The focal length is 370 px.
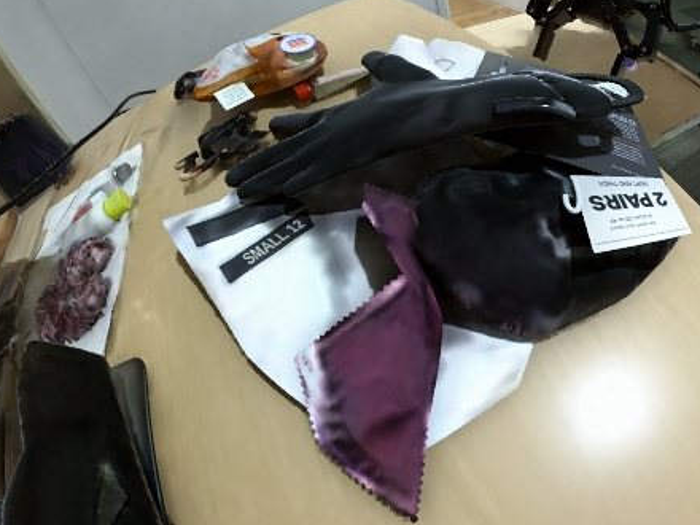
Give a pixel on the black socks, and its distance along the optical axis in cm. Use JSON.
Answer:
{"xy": [487, 266], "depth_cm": 14.2}

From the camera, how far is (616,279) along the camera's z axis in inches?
5.19

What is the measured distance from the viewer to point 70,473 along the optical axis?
119 millimetres

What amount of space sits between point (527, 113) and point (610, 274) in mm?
80

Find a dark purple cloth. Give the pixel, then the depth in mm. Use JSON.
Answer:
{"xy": [346, 390], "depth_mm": 142}

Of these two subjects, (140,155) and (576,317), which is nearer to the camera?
(576,317)

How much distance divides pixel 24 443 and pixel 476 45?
1.466 ft

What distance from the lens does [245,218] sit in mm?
230

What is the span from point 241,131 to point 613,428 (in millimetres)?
320

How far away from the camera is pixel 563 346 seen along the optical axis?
0.470 feet

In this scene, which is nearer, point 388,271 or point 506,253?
point 506,253

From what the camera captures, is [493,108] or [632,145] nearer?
[493,108]

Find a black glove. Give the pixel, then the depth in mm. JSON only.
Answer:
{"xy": [490, 104], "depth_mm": 145}

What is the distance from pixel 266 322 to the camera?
18.0 centimetres

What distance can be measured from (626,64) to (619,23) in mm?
41

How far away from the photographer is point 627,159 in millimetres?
156

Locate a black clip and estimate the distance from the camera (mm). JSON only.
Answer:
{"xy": [229, 143], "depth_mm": 279}

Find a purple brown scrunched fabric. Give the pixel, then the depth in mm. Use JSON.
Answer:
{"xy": [48, 320], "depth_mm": 229}

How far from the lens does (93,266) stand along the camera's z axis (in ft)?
0.84

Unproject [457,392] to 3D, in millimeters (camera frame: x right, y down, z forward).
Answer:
(45, 55, 145)

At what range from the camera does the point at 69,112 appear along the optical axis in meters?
0.80

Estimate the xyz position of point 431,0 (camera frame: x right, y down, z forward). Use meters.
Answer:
(0.307, -1.011, 1.145)
